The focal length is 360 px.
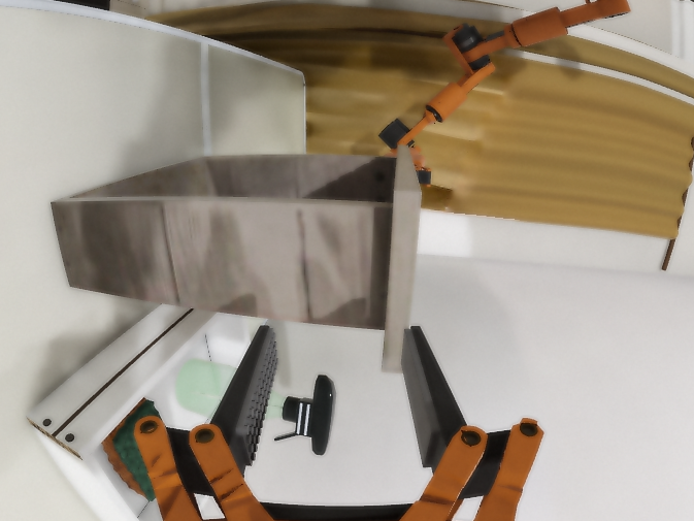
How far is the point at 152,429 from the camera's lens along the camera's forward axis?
3.54 inches

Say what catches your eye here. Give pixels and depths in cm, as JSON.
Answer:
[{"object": "grey wooden box", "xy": [289, 239], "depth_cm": 21.8}]

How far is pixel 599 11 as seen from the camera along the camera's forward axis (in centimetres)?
48.1

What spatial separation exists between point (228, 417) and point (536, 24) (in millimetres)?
860

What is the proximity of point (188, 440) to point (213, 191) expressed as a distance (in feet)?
1.511

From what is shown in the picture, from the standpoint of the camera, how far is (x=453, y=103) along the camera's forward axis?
77.9 cm

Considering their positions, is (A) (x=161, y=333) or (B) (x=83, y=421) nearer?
(B) (x=83, y=421)

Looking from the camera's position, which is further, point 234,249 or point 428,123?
point 428,123

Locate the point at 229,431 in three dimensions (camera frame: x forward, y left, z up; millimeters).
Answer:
(99, 36, -53)

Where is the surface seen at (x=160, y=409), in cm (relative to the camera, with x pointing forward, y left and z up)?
(38.2, 23.0, -18.5)

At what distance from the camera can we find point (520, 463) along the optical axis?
0.262 ft

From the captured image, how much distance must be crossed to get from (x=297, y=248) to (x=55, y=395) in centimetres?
26.5

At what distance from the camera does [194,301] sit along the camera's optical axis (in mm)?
247

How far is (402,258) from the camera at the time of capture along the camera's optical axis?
188mm

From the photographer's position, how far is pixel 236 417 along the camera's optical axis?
105mm

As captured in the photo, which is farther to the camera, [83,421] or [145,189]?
[145,189]

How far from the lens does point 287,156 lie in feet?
1.533

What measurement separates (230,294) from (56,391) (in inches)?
8.17
